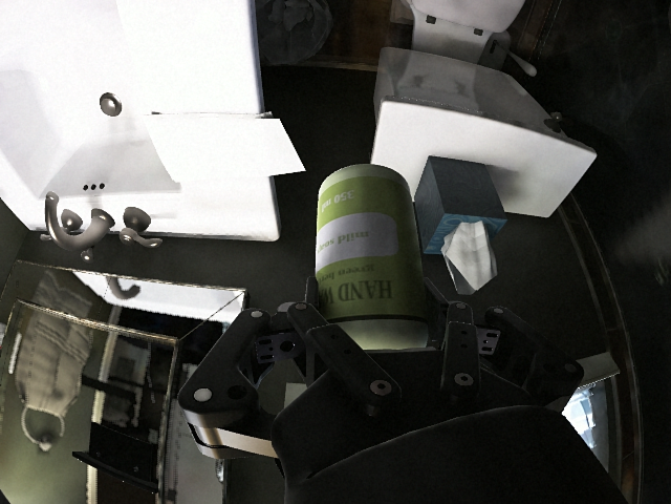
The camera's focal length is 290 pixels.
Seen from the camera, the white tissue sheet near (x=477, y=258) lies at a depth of 0.387 m.
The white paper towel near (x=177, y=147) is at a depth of 0.318 m.
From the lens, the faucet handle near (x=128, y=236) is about 0.412 m away.
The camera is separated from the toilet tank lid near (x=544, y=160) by 0.428 m.
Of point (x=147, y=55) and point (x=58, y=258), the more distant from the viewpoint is point (x=58, y=258).
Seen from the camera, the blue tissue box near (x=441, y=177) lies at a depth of 0.426 m.
